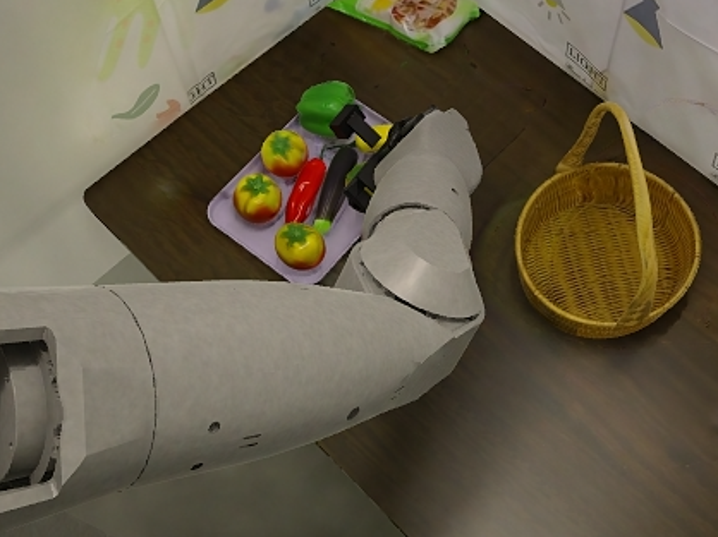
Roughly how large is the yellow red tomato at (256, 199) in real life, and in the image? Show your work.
Physical span ~ 7.0 cm
Edges: (239, 182), (274, 216)
Apparent span = sqrt((274 - 239)**2 + (216 - 182)**2) = 49 px
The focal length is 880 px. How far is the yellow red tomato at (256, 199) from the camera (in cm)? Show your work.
Depth = focal length * physical span / apparent span = 880 * 7.0 / 49 = 125.7 cm
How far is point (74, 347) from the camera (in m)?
0.417
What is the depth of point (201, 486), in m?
1.927
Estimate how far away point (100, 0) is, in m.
1.143
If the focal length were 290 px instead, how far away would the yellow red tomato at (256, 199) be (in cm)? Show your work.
Depth = focal length * physical span / apparent span = 290 * 7.0 / 49 = 41.4 cm
